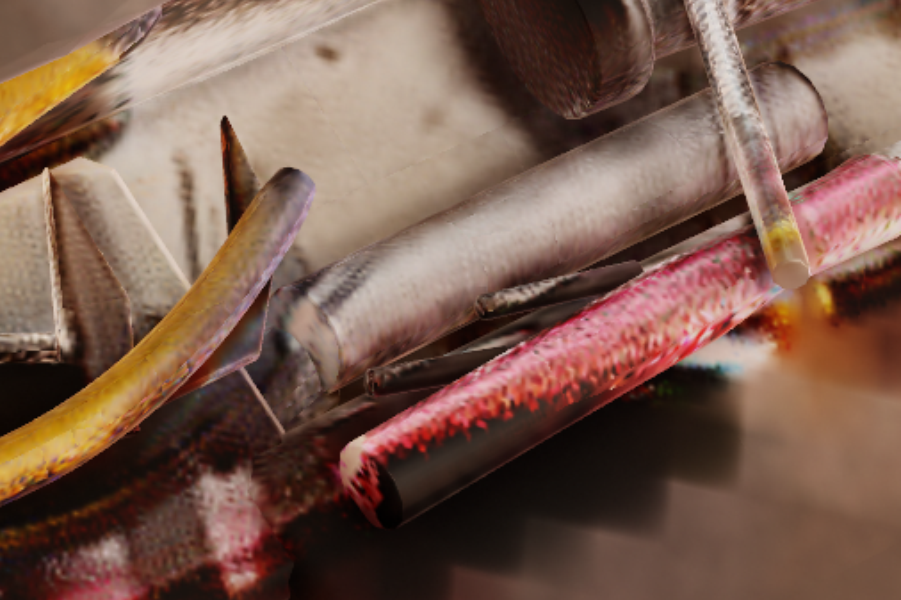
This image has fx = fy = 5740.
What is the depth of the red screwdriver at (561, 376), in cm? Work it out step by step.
Physical size ≈ 1.3 cm
Opposite edges: (536, 333), (585, 416)
Apparent size = √((585 - 536)² + (416 - 333)²) = 96 px
Depth = focal length × physical size / apparent size = 5740 × 1.3 / 96 = 77.7 cm
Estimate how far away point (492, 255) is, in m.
0.810
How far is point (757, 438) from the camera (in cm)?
80.0
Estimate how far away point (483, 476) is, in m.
0.782
